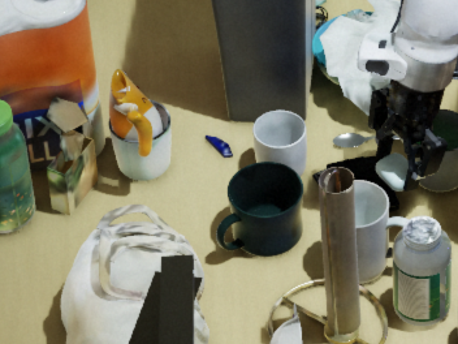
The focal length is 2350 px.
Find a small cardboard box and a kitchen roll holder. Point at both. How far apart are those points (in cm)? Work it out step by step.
Small cardboard box: pixel (77, 150), depth ≈ 333.6 cm
Kitchen roll holder: pixel (342, 338), depth ≈ 317.3 cm
Gap across the image ≈ 45.5 cm
Depth gap = 333.6 − 317.3 = 16.3 cm
Distance = √(gap across the image² + depth gap²) = √(45.5² + 16.3²) = 48.3 cm
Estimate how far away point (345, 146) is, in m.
3.442
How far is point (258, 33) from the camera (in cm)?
334.4
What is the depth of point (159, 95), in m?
3.528
